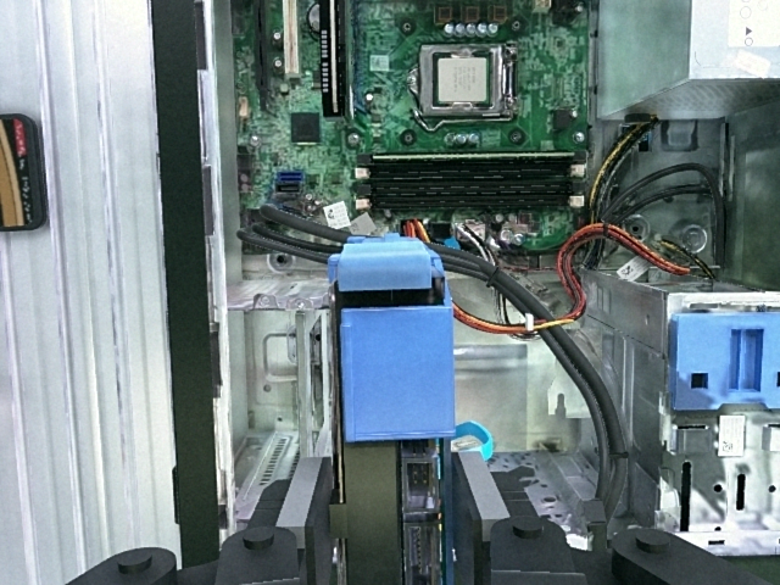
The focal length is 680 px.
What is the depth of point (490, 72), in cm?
46.9
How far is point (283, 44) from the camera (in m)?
0.468
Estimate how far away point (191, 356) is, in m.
0.338
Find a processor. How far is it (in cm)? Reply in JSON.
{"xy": [473, 72], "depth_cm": 46.5}
